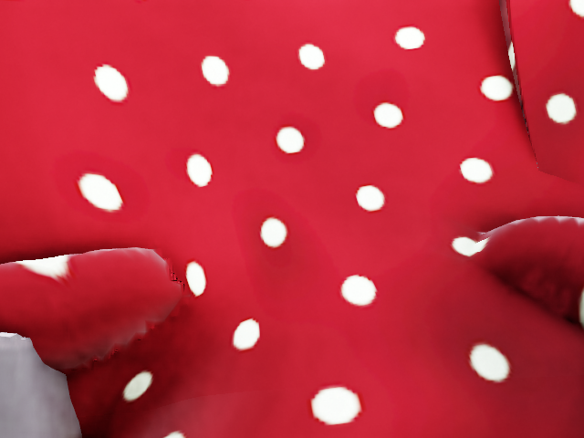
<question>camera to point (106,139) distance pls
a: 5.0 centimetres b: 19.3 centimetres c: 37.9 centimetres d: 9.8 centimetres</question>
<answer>d</answer>
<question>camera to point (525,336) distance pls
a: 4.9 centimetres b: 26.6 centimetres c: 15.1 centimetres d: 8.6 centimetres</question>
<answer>d</answer>
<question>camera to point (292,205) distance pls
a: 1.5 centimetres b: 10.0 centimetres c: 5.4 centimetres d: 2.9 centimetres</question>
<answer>b</answer>
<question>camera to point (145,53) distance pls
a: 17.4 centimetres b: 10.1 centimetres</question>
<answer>b</answer>
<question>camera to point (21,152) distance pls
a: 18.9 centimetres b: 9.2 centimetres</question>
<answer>b</answer>
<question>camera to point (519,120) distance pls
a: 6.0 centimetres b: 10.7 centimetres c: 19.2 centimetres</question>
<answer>b</answer>
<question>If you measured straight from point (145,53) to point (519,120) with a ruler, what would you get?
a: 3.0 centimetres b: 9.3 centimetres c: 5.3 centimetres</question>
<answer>c</answer>
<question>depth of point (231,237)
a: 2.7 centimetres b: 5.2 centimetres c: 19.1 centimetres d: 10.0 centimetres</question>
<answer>d</answer>
